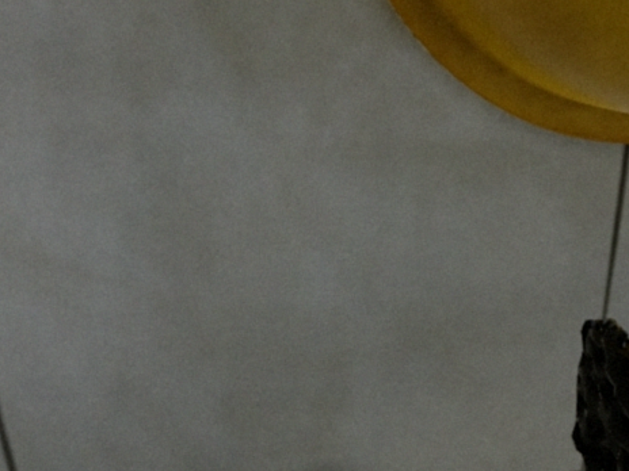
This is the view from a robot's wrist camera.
- So how far away from us is point (118, 351) in this picture?
[A] 57.8 centimeters
[B] 30.5 centimeters
[C] 16.1 centimeters
- B
- Estimate how far from the lens point (279, 186) is.
[A] 7.6 centimeters
[B] 14.8 centimeters
[C] 28.6 centimeters
- C
- Could you estimate how far point (576, 200) is from the camera?
[A] 86.3 centimeters
[B] 32.5 centimeters
[C] 140.6 centimeters
[D] 53.0 centimeters
- B
- Along the viewing direction, how far away is point (8, 163)?
[A] 25.6 centimeters
[B] 15.5 centimeters
- A
- what is distance of point (578, 202) to the camera
[A] 66.9 centimeters
[B] 15.8 centimeters
[C] 32.6 centimeters
- C
